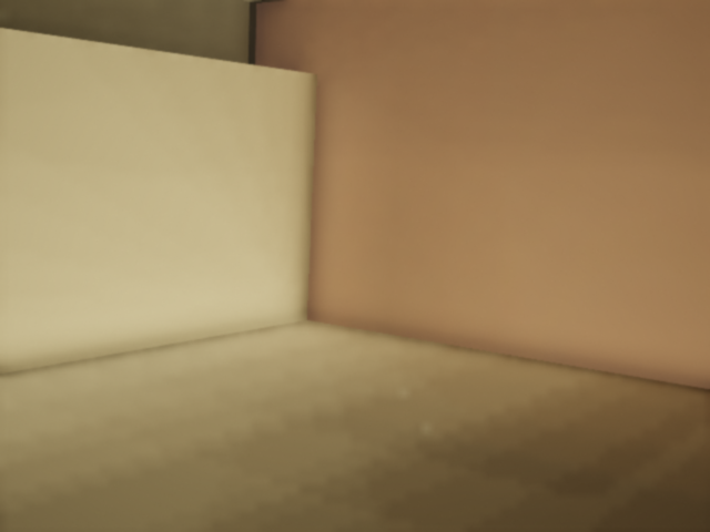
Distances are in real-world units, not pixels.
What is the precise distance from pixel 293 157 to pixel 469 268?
0.293ft

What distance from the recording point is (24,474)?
0.20 meters

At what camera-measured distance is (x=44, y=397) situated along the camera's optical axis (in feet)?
0.87

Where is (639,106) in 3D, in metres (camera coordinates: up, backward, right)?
(0.053, -0.312, 0.095)

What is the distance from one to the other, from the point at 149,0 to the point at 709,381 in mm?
247

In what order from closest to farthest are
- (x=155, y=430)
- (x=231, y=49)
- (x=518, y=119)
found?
(x=155, y=430), (x=518, y=119), (x=231, y=49)

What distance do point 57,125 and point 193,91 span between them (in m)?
0.06

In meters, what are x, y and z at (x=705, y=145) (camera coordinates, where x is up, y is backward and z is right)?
(0.039, -0.300, 0.112)

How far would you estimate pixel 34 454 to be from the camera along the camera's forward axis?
0.703 ft

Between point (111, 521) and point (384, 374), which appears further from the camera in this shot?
point (384, 374)

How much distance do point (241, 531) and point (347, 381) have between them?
0.403ft

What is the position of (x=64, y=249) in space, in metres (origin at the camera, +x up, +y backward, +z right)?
(0.005, -0.304, -0.094)

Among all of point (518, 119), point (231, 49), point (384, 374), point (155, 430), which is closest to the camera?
point (155, 430)

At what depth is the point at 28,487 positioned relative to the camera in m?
0.19

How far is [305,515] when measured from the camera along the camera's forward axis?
0.18 m

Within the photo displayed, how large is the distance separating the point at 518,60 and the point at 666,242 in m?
0.09

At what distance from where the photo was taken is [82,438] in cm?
22.8

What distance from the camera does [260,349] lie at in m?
0.34

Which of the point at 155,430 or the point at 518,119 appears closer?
the point at 155,430

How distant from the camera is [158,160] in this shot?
1.087 feet

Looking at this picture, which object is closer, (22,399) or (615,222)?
(22,399)

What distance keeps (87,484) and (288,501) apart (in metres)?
0.04

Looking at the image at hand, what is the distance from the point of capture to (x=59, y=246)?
0.992ft
